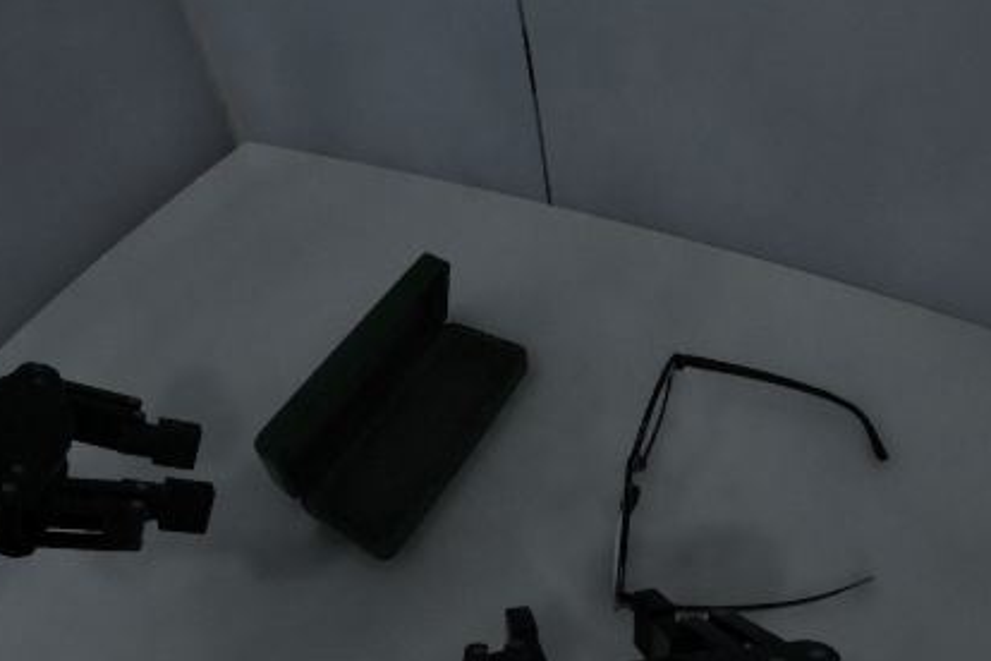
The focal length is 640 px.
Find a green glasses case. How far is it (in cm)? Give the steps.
Pixel: (398, 446)
Edge pixels: (334, 349), (461, 465)
Apparent span = sqrt((461 - 334)^2 + (465 - 349)^2) = 172 px
Physical span ≈ 9.9 cm
Depth = focal length * physical span / apparent span = 640 * 9.9 / 172 = 36.8 cm
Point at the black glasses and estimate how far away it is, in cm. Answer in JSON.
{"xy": [628, 489], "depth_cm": 27.4}
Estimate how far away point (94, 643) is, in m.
0.311
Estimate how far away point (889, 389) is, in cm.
32.2
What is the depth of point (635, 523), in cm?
31.1
